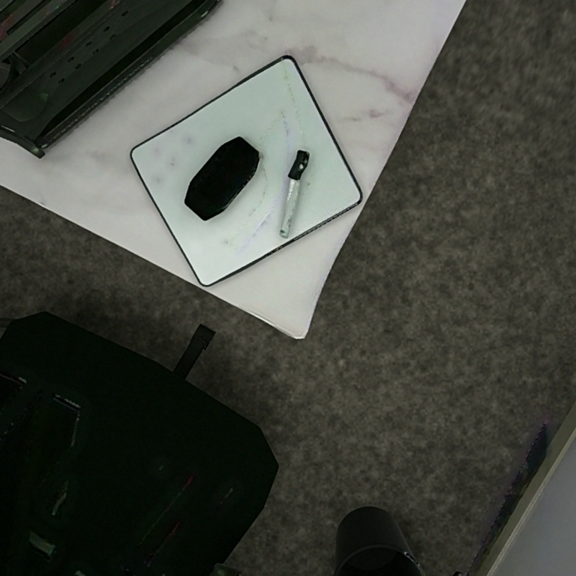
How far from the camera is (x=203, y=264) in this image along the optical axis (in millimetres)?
862

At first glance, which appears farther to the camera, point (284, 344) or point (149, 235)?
point (284, 344)

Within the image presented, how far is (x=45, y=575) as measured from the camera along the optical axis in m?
1.157

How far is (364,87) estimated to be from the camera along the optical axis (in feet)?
2.791

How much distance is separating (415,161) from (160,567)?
107.1 centimetres

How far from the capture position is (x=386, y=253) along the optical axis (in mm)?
1570

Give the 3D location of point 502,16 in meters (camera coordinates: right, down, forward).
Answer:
(0.522, -0.661, 1.532)

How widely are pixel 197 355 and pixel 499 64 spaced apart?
101.9 centimetres

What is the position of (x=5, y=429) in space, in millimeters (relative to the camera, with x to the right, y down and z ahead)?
(-512, 256, 1140)

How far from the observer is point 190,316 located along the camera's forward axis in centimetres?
158.0

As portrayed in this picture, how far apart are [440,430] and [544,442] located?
0.266m

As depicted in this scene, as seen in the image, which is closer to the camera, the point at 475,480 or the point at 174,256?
the point at 174,256

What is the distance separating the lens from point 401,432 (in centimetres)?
160.1

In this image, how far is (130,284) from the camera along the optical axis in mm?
1574

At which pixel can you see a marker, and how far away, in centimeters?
(293, 192), 83.7 centimeters

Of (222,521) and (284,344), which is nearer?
(222,521)

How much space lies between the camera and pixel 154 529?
115.1 centimetres

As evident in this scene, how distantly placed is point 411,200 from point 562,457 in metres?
0.730
